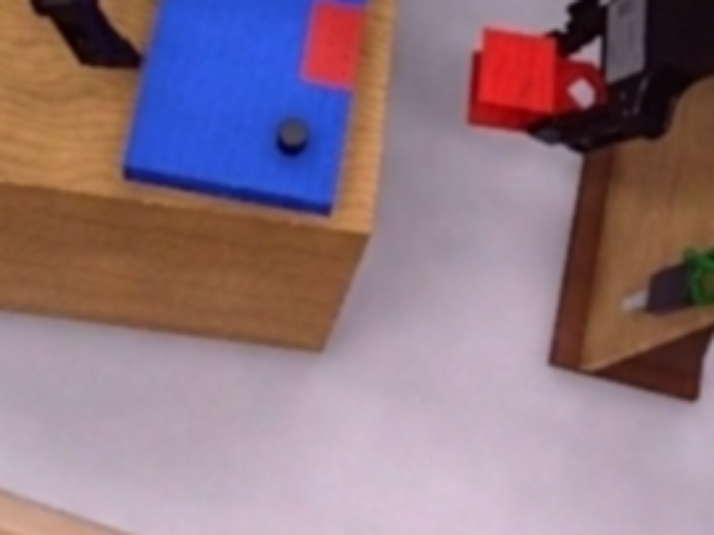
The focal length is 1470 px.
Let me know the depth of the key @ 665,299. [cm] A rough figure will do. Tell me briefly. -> 84 centimetres or so.
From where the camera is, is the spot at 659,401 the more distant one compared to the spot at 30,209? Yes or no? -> yes
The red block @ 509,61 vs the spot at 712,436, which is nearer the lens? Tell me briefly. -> The red block @ 509,61 is in front.
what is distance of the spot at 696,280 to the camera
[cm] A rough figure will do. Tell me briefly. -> The camera is 83 centimetres from the spot at 696,280.
